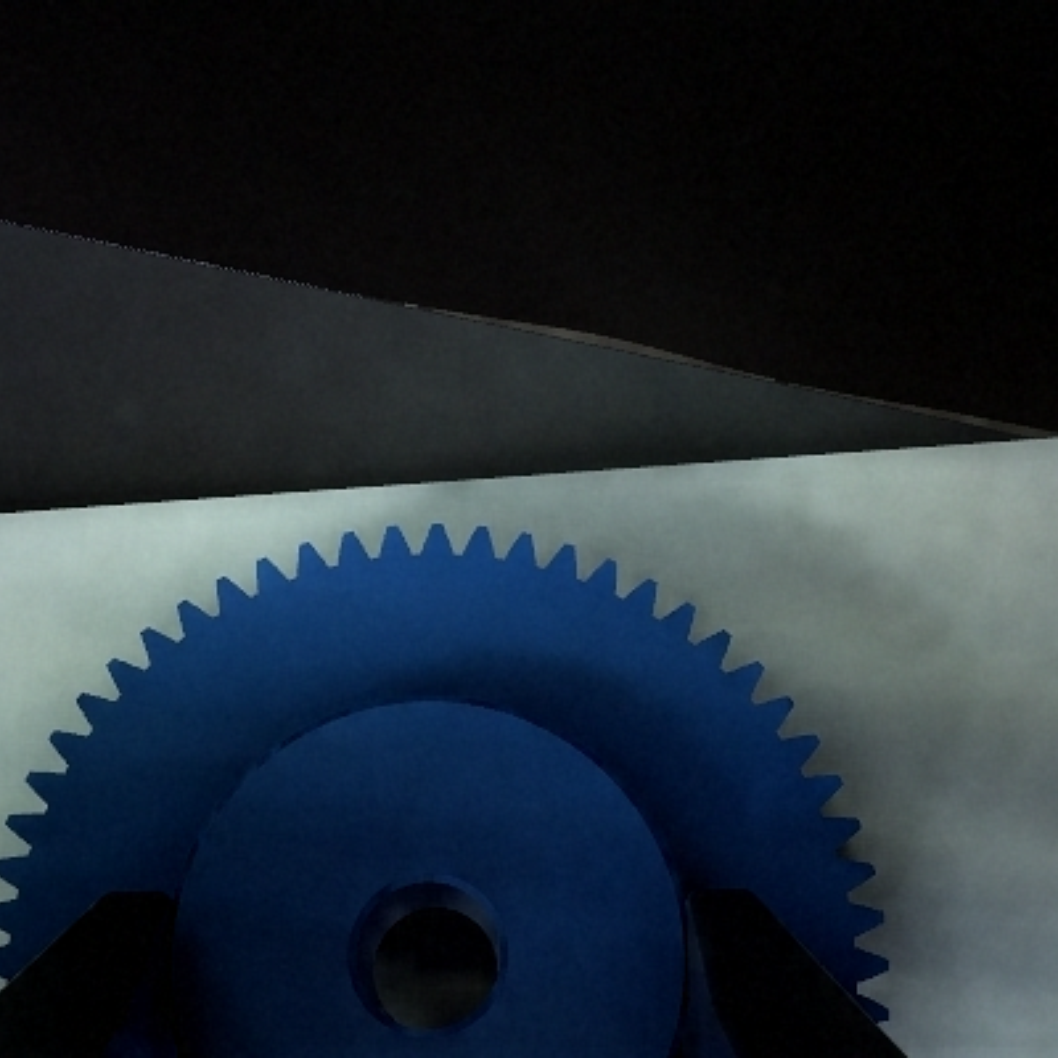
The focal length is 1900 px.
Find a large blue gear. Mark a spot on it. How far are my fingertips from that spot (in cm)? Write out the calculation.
Where the fingertips would meet: pixel (406, 957), depth ≈ 12.4 cm
Large blue gear: pixel (390, 784), depth ≈ 12.2 cm
Forward = object depth − fingertip depth = 12.2 − 12.4 = -0.2 cm
Right of the fingertips ≈ -0.1 cm
Down from the fingertips ≈ -1.2 cm
Distance = √(forward² + right² + down²) = √((-0.2)² + (-0.1)² + (-1.2)²) = 1.2 cm
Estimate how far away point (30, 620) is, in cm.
16.1
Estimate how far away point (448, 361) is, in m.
0.174
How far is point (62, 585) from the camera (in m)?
0.162
